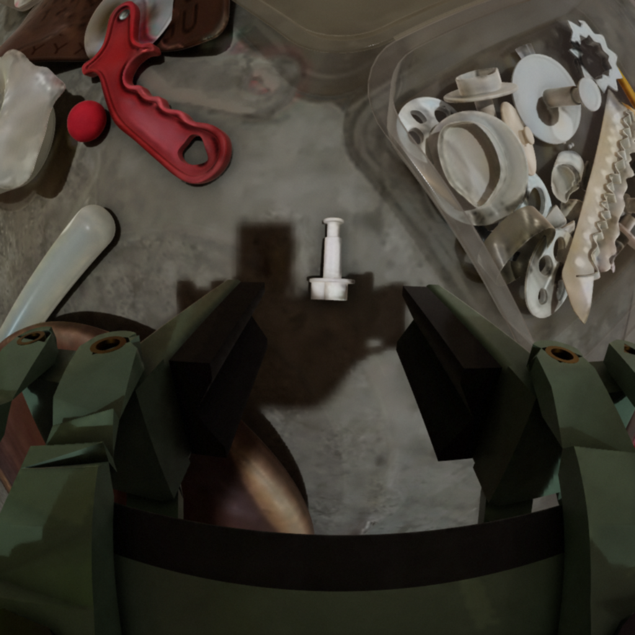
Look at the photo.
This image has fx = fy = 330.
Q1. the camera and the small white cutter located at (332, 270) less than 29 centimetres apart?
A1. Yes.

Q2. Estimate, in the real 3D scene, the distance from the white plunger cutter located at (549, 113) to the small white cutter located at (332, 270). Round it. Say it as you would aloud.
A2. Fifteen centimetres.

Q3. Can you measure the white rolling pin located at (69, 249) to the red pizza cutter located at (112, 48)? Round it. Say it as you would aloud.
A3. Twelve centimetres.

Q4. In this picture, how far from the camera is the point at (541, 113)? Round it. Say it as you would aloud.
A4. Thirteen centimetres.

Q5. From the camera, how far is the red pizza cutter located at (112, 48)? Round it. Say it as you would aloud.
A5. Twelve centimetres.

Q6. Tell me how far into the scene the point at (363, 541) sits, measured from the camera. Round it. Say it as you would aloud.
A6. Two centimetres.

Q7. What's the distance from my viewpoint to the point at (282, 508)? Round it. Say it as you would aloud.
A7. Fifteen centimetres.

